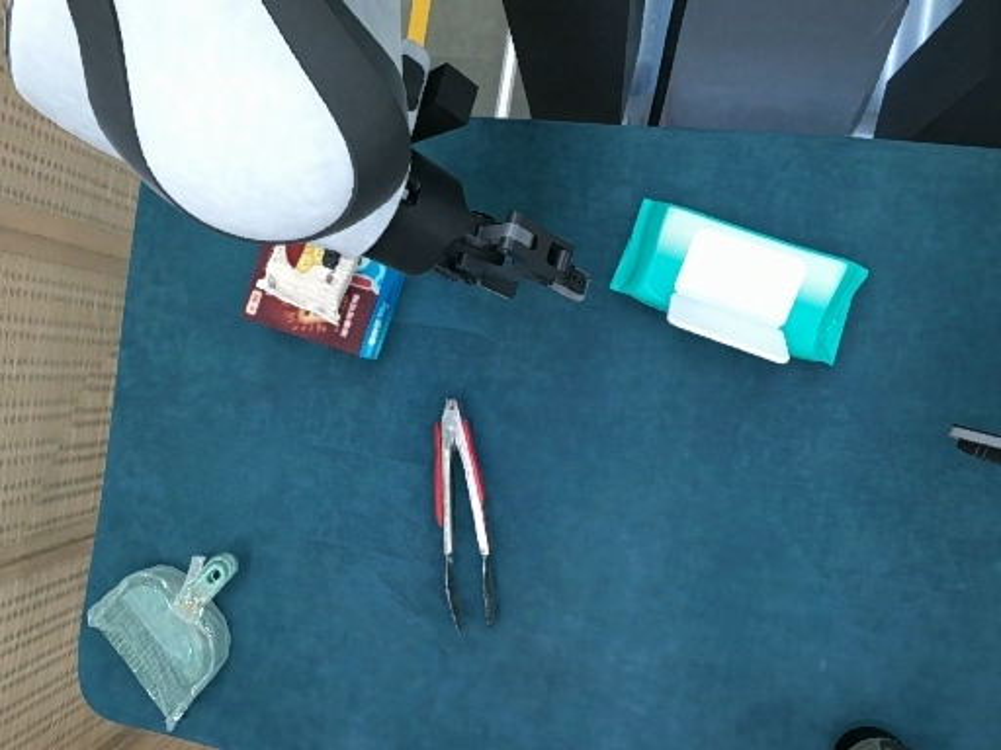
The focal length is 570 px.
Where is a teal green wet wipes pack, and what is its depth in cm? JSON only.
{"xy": [718, 274], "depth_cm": 51.2}
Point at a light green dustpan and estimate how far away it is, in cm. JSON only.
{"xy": [155, 606], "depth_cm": 61.4}
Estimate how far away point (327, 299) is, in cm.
54.8
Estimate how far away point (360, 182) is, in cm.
19.6
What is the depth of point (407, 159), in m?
0.211
